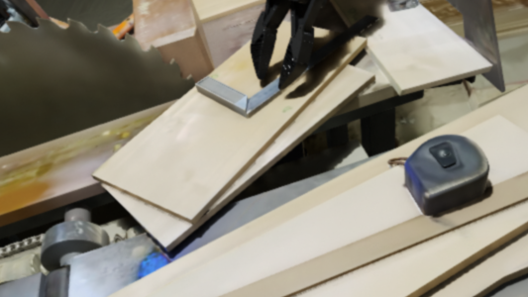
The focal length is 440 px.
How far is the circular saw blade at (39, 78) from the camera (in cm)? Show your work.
True span ≈ 20.8 cm
Opposite edges: (20, 21), (59, 138)
Span in pixels = sqrt((59 - 20)^2 + (138 - 21)^2) = 123 px
Distance = focal length * true span / span in pixels = 440 * 20.8 / 123 = 74.4 cm
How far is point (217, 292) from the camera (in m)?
0.494
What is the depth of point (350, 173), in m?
0.586
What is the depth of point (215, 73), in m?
0.781
